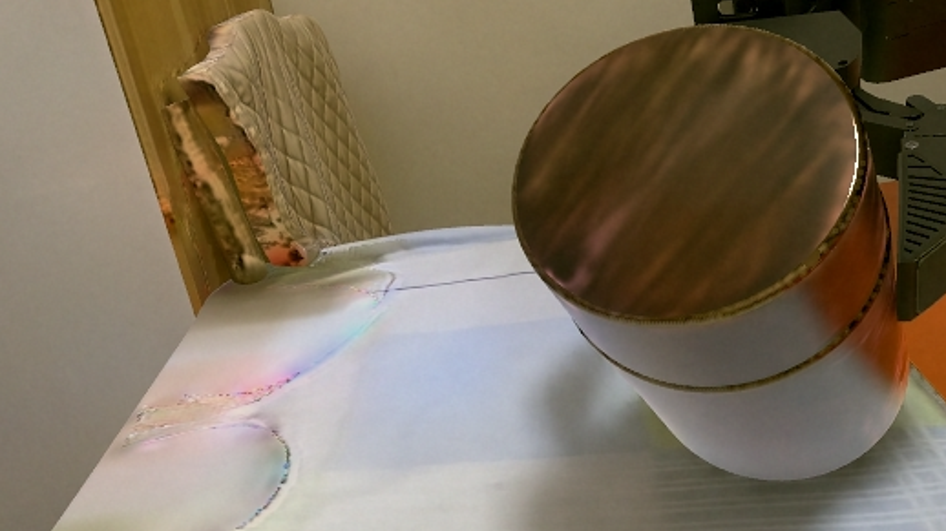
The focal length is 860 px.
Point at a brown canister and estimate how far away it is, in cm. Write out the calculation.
Position in the image: (727, 148)
Edge pixels: (558, 302), (887, 213)
Size in pixels = sqrt((887 - 558)**2 + (302 - 213)**2) = 341 px
Real size ~ 9.7 cm
Depth = focal length * real size / size in pixels = 860 * 9.7 / 341 = 24.5 cm
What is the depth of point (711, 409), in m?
0.291
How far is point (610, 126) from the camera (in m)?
0.273
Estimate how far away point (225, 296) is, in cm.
69.2
